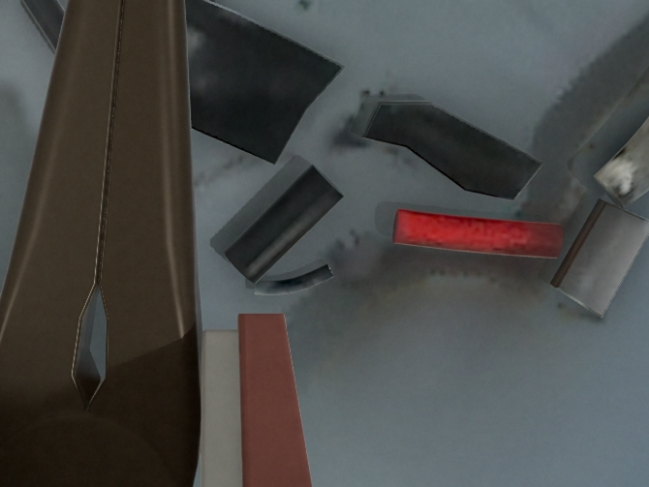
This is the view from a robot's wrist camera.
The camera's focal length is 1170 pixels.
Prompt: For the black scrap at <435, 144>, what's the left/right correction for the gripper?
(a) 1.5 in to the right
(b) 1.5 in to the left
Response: a

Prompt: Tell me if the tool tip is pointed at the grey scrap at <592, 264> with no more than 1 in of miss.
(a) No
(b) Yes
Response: a

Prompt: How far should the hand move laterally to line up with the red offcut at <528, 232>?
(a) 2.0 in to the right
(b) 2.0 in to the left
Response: a

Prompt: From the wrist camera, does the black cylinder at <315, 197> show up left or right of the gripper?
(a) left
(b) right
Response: b

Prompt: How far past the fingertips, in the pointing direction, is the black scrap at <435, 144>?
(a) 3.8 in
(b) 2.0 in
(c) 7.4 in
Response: b

